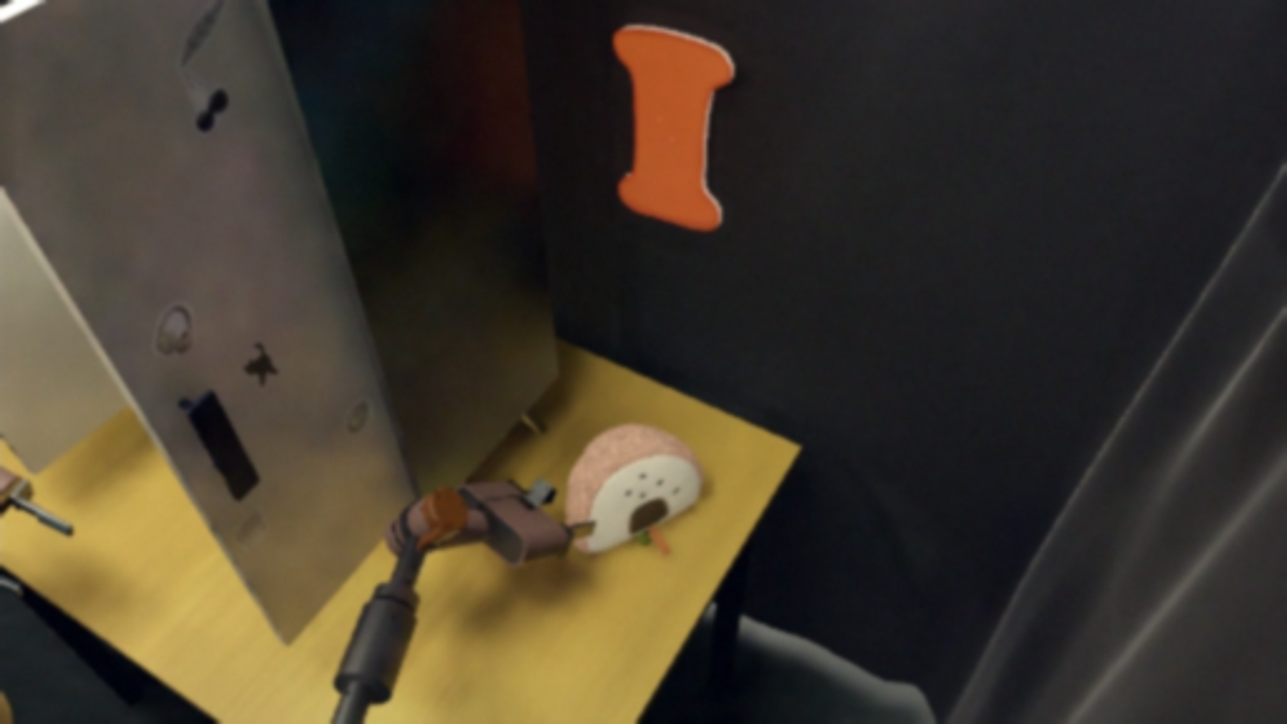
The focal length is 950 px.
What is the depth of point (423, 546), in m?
1.076
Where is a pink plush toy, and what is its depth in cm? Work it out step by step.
Position in the image: (659, 473)
Endpoints: (568, 487), (700, 491)
Apparent span = sqrt((700 - 568)**2 + (491 - 487)**2) = 132 px
Real span ~ 20.6 cm
Distance = focal length * real span / apparent span = 950 * 20.6 / 132 = 148.3 cm
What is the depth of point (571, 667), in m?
1.306
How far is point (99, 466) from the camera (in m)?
1.538
